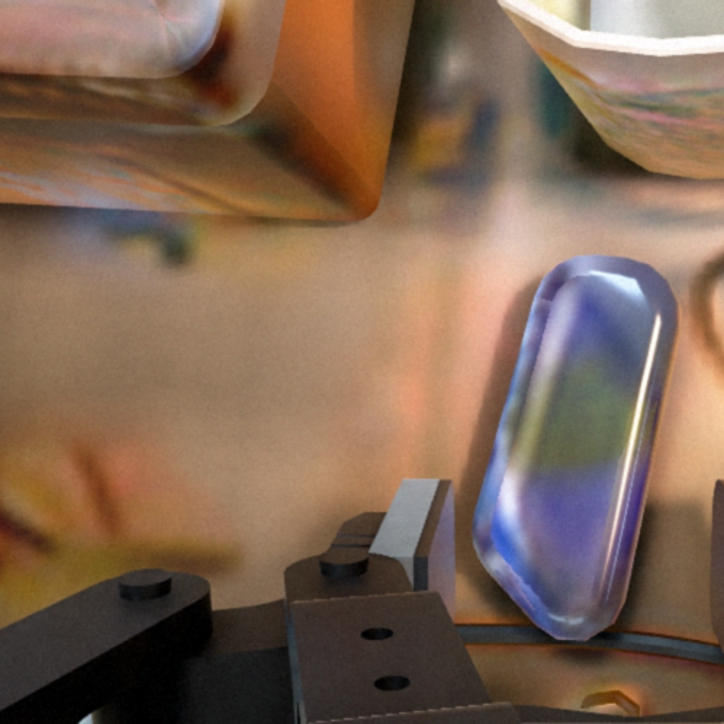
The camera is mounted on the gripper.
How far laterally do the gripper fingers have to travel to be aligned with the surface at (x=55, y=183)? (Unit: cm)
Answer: 8.5 cm left, approximately.
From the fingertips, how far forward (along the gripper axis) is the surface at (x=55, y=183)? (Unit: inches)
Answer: Close to 1.8 in.
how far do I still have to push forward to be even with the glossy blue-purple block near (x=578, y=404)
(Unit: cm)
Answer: 1.9 cm from the fingertips.
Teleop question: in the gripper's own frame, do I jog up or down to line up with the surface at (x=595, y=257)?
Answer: Go up.
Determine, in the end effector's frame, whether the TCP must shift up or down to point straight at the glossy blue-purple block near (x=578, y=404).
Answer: Move up.
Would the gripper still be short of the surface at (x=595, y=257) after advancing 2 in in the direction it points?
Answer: no
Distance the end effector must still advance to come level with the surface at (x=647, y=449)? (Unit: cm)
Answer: 1.7 cm.
